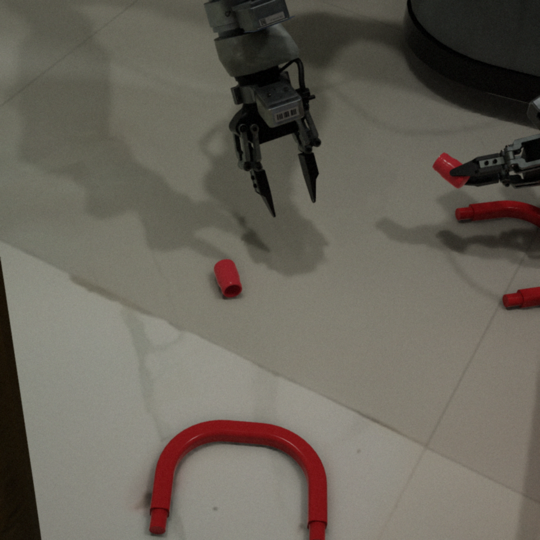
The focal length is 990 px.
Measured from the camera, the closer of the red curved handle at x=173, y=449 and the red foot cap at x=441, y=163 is the red curved handle.
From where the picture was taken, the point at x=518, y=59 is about 55 inches away.
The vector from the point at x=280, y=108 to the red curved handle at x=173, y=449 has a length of 15 inches.
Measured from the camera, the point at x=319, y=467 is 40 inches away.
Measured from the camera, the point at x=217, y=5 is 42 inches away.
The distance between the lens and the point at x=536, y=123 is 48 inches.
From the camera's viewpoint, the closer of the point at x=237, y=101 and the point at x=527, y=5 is the point at x=237, y=101.
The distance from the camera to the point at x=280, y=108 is 41 inches.
